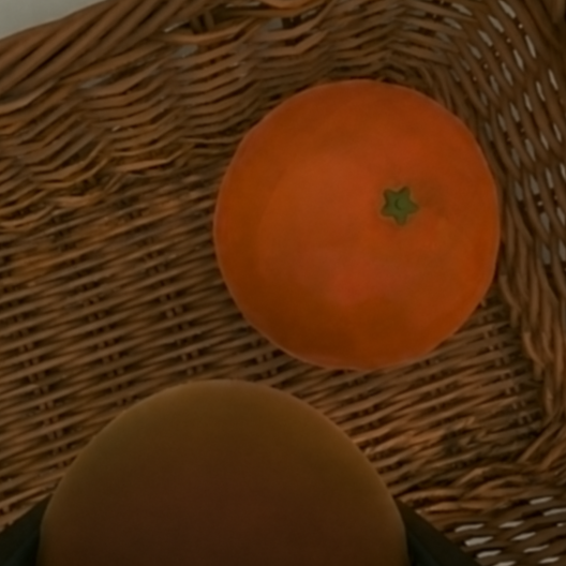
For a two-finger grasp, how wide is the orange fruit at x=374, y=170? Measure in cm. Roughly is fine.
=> Around 7cm across.
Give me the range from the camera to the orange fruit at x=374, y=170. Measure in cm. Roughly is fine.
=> Approximately 12cm.
